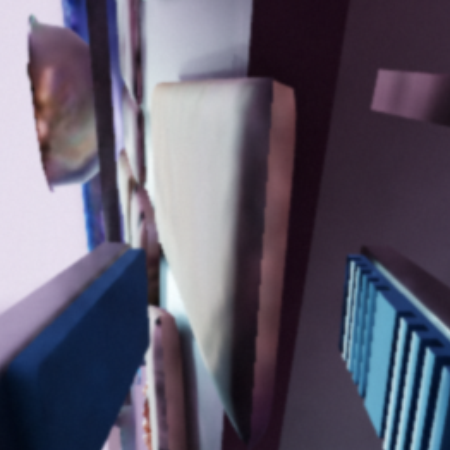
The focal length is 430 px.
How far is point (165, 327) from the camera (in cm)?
27.6
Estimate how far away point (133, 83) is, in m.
0.383
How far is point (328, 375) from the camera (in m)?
0.226
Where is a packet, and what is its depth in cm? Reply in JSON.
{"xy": [225, 241], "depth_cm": 10.7}
